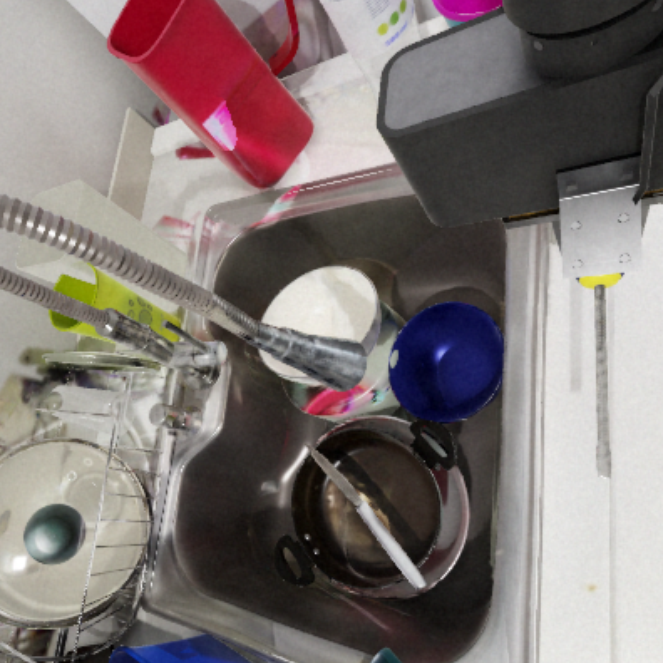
**Question:** Is the metallic tap near (334,355) farther from the camera than the red plastic jug near (201,66)?
**Answer:** No.

**Question:** How far away from the viewer does the white handled knife near (384,536) sit? Measure in inches. No need to be exact.
**Answer:** 20

**Question:** Does the surface at (380,605) or the surface at (416,305) sit farther from the camera?
**Answer:** surface at (416,305)

